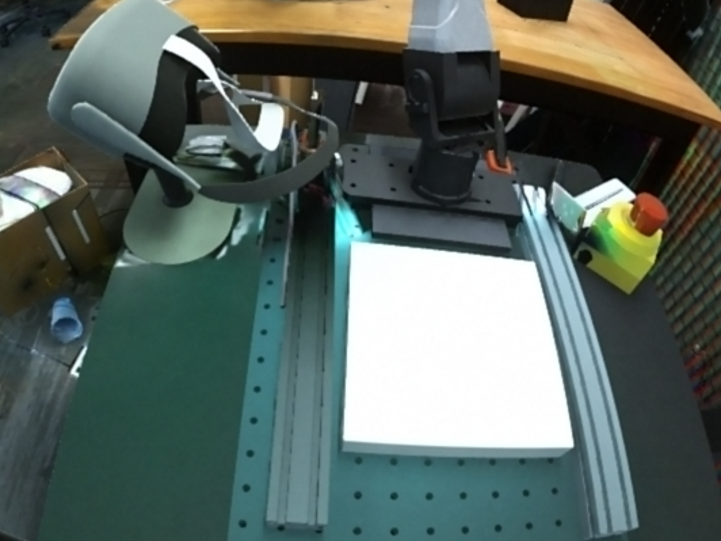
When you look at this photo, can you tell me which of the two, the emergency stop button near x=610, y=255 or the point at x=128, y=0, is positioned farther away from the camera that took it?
emergency stop button near x=610, y=255
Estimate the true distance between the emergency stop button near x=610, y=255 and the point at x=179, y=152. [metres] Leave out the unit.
0.494
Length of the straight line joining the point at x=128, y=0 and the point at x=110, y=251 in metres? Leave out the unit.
1.204
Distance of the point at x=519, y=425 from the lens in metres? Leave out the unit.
0.333
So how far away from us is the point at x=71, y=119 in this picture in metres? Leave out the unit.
0.310
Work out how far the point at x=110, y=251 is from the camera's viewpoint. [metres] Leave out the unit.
1.377
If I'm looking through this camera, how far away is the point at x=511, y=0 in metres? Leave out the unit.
0.818
